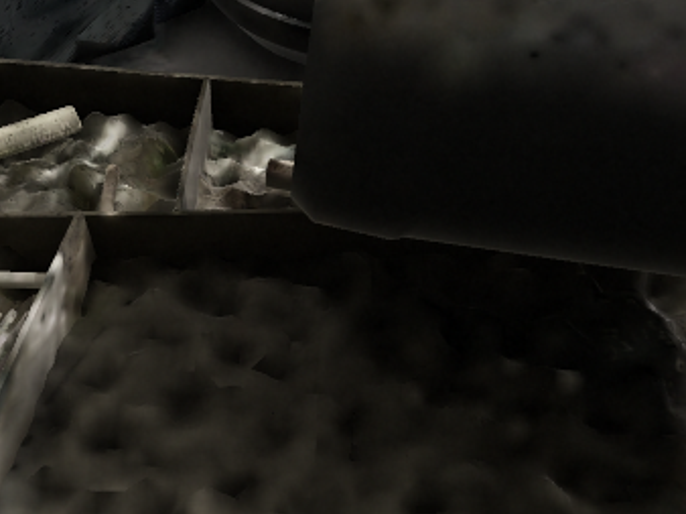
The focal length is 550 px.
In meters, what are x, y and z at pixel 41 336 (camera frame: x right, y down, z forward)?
(-0.075, 0.020, 0.127)

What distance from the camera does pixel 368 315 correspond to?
6.44 inches

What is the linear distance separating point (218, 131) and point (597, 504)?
15.9 cm

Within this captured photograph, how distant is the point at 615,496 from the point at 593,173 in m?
0.082

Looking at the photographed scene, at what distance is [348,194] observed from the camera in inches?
4.37

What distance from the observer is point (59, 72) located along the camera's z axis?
0.188m

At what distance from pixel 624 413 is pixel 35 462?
14.2 cm

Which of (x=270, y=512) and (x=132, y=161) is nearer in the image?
(x=270, y=512)

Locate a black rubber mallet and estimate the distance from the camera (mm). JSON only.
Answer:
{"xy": [662, 145], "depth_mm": 102}

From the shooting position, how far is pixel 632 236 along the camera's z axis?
0.382 feet

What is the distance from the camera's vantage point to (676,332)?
17.4 cm

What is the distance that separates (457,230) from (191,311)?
74 millimetres

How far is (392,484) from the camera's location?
138 millimetres

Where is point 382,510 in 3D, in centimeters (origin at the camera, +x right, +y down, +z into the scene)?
(0.7, 5.5, 13.1)

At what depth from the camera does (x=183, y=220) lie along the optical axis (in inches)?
5.92

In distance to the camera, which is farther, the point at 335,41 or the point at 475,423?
the point at 475,423

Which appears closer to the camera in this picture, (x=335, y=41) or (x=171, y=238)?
(x=335, y=41)

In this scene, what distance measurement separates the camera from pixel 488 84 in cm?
9.7
